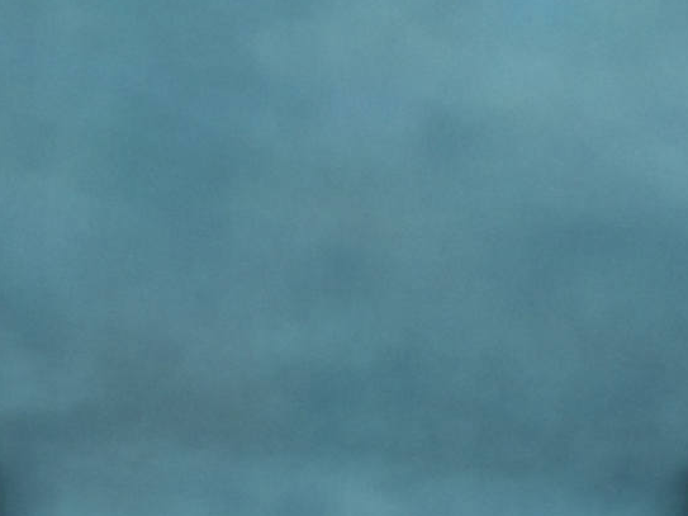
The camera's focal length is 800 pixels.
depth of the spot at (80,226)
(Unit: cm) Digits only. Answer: 8.5
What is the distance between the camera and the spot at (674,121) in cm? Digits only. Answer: 8.2
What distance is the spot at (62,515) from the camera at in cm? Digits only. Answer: 9.7
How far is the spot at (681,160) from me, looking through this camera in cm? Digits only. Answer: 8.3
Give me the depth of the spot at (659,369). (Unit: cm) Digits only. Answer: 9.1
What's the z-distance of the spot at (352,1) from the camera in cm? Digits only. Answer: 7.8
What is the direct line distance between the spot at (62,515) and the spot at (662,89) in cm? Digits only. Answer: 8.3
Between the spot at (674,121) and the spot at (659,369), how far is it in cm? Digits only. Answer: 2.8
